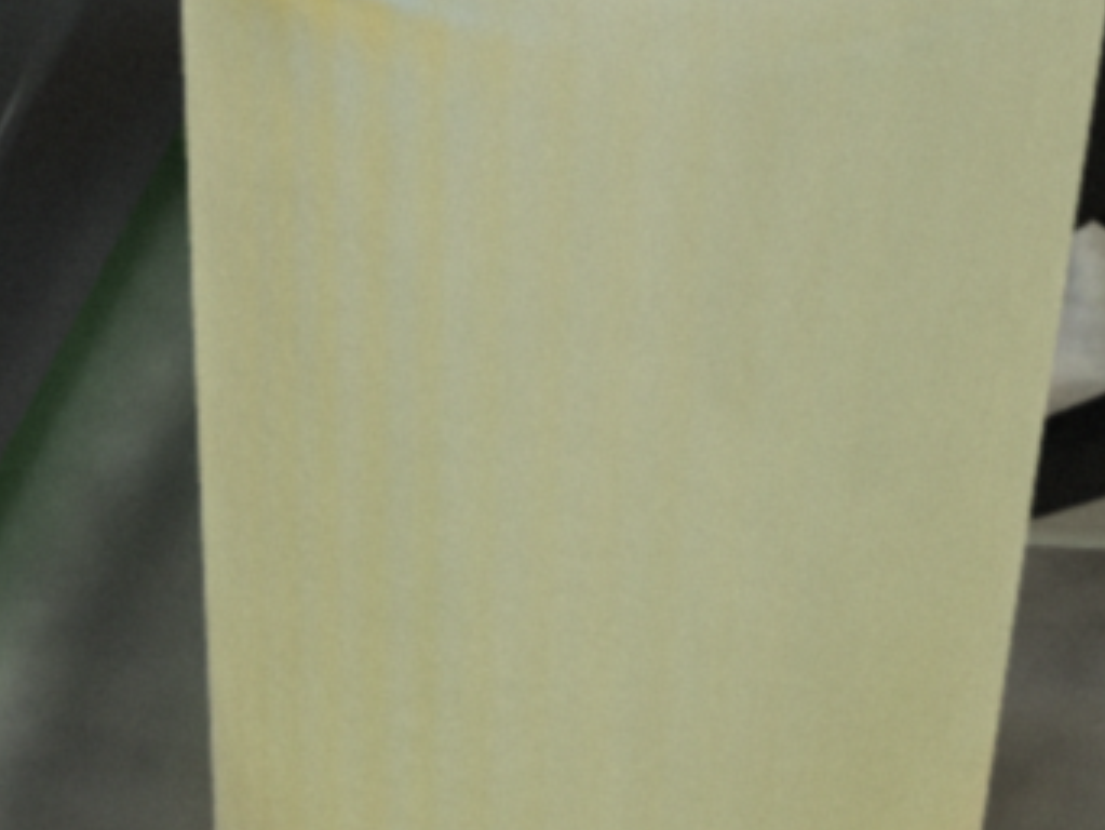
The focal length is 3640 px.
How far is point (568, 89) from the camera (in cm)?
26.8
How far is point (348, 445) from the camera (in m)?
0.301
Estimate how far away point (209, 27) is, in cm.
29.3
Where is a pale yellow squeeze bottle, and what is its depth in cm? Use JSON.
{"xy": [721, 43], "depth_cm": 26.4}
